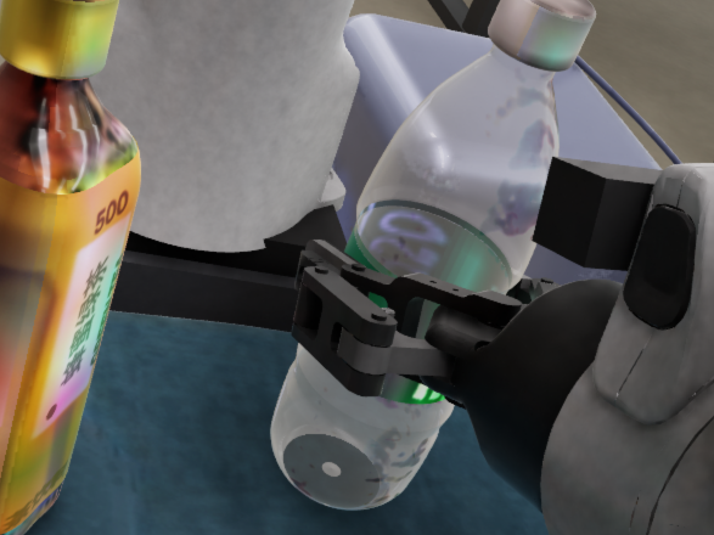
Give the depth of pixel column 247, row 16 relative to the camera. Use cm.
~59.5 cm
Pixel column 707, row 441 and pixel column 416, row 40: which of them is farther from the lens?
Pixel column 416, row 40
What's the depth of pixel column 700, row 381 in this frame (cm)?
~34.4 cm
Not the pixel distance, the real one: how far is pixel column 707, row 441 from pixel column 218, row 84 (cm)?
~34.1 cm
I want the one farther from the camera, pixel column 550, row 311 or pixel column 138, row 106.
Pixel column 138, row 106
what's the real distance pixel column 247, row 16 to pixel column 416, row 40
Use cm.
~33.6 cm
